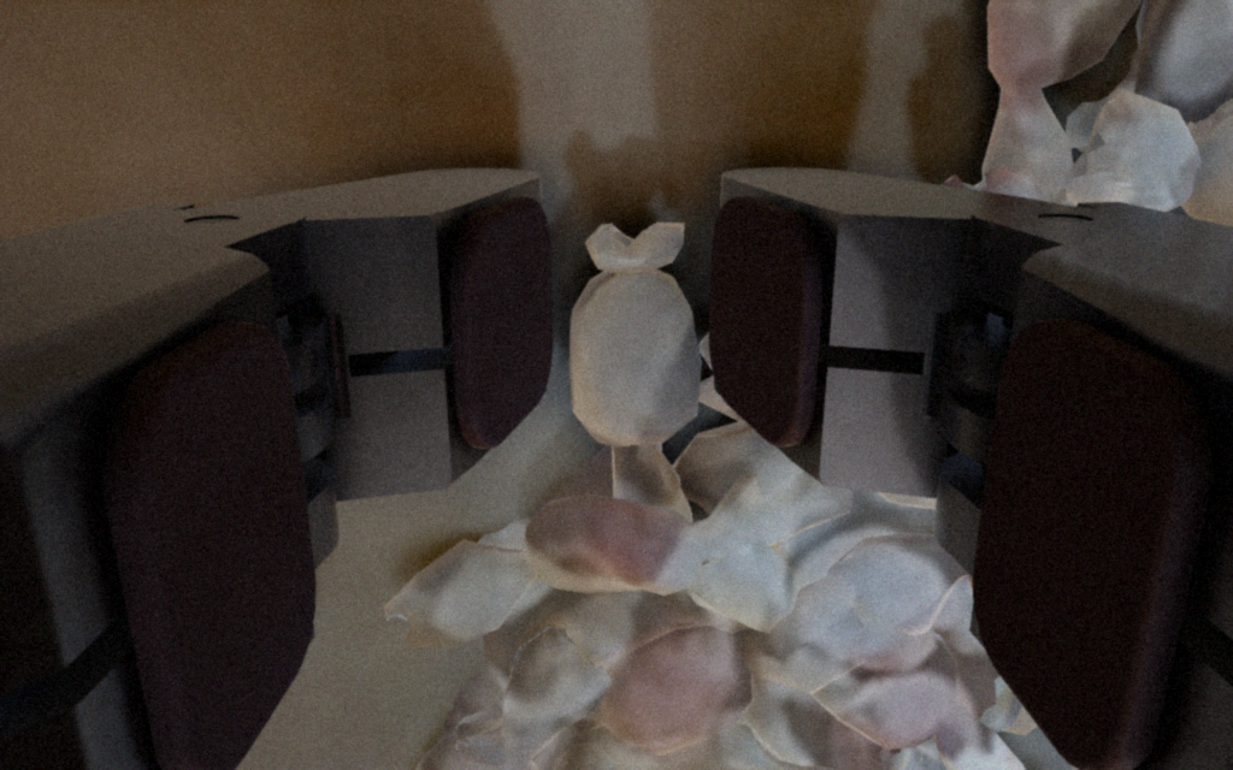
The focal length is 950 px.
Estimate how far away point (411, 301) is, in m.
0.106
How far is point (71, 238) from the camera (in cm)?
8.3
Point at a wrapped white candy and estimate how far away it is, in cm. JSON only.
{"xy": [659, 395], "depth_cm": 15.0}
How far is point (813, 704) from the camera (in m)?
0.173
